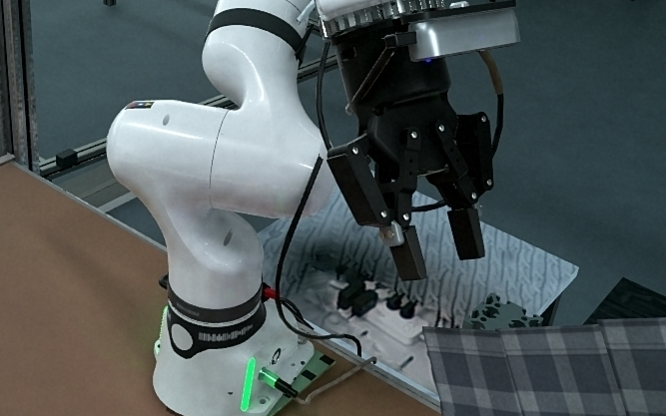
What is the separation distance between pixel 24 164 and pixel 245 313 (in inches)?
27.58

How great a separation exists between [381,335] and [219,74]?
875mm

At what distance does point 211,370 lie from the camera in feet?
3.873

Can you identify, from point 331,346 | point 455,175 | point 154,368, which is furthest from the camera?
point 331,346

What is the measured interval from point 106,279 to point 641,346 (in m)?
1.000

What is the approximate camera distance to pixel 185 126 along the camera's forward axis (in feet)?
3.405

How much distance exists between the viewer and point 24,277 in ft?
4.647

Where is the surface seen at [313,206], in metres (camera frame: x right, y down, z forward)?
(-0.021, -0.002, 1.049)

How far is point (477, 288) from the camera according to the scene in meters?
2.015

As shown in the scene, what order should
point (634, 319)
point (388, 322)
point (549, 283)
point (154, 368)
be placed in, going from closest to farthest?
point (634, 319) → point (154, 368) → point (388, 322) → point (549, 283)

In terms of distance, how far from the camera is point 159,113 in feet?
3.435

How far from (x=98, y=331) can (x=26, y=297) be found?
0.414 feet

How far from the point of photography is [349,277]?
1997mm

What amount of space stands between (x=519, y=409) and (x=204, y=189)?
0.481 metres

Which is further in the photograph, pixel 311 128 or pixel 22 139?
pixel 22 139

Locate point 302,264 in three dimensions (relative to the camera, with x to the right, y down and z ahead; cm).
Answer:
(-6.4, 11.7, 201.6)

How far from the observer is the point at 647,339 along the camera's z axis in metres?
0.570

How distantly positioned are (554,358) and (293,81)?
56.1 centimetres

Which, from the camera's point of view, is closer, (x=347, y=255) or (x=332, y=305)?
(x=332, y=305)

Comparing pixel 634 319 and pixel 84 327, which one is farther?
pixel 84 327

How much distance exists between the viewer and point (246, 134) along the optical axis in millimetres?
1035

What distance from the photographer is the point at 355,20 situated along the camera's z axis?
0.660m

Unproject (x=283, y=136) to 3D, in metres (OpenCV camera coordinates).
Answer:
(-0.053, -0.076, 1.037)
